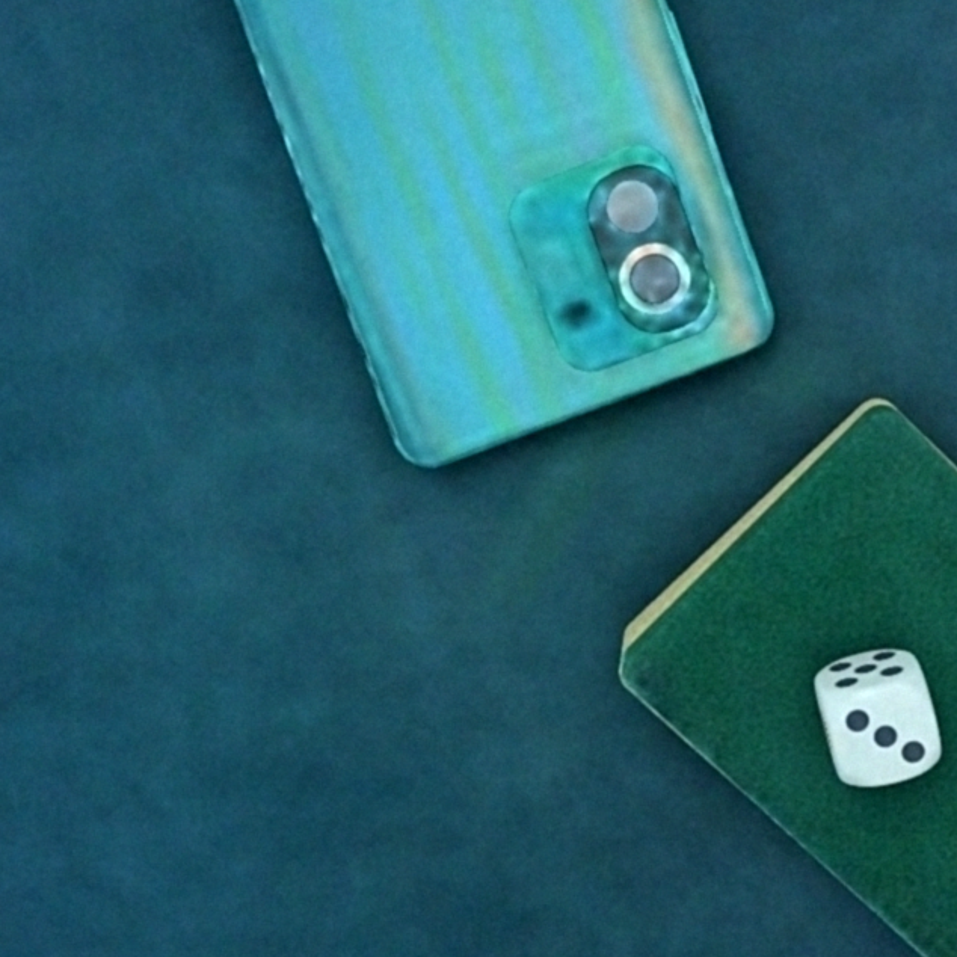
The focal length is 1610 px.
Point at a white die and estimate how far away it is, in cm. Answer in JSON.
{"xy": [894, 732], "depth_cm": 26.4}
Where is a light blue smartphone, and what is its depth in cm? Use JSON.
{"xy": [489, 50], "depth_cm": 27.3}
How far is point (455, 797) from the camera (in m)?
0.313
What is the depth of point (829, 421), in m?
0.298
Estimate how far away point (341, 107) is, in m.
0.274
